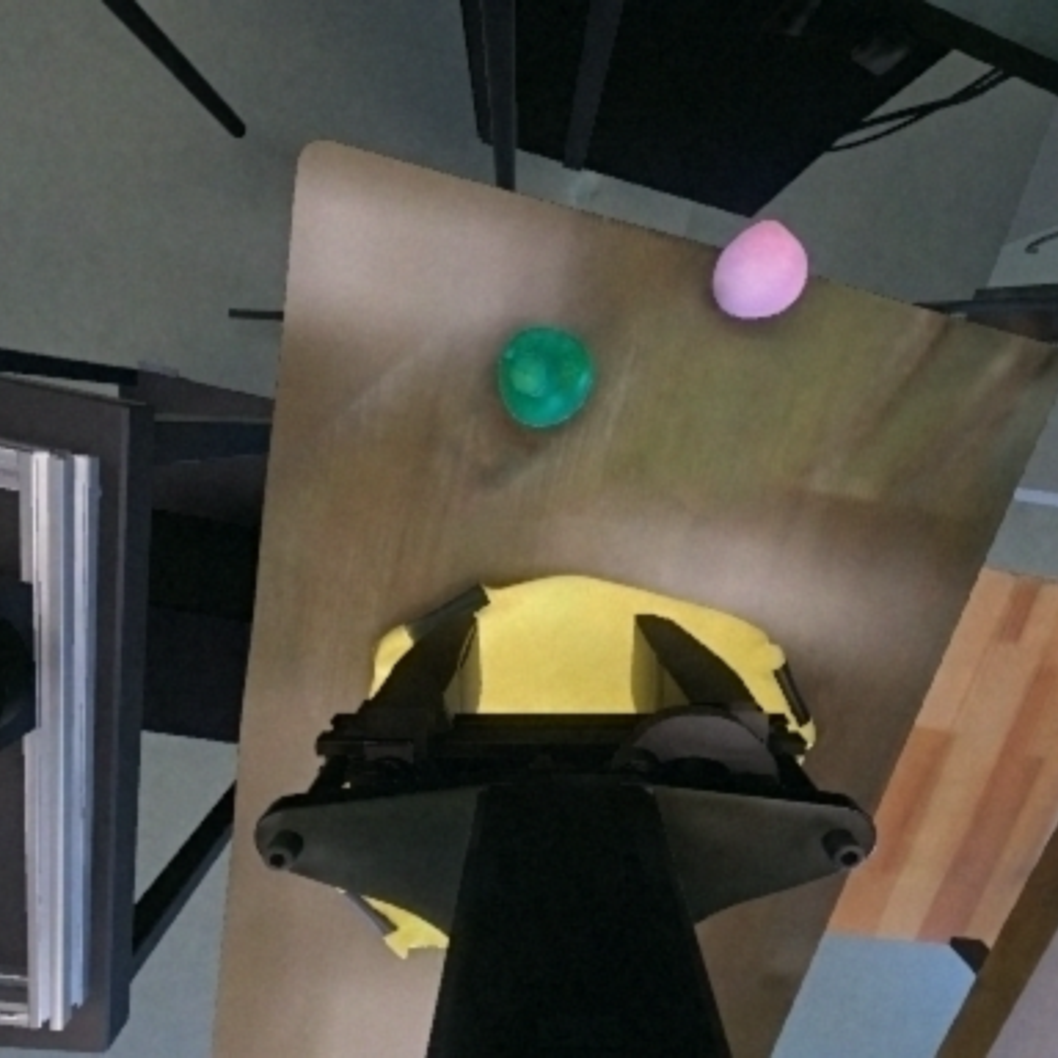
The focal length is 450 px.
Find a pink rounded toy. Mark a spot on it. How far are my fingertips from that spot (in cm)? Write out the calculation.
Where the fingertips would meet: at (558, 652), depth ≈ 13.7 cm
Pink rounded toy: at (753, 274), depth ≈ 20.7 cm
Ahead = object depth - fingertip depth = 20.7 - 13.7 = 7.0 cm
Right of the fingertips ≈ 9.2 cm
Down from the fingertips ≈ -15.5 cm
Total distance = √(ahead² + right² + down²) = √(7.0² + 9.2² + (-15.5)²) = 19.3 cm
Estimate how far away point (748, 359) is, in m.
0.25
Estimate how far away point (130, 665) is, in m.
0.28
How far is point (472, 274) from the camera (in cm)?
23.4
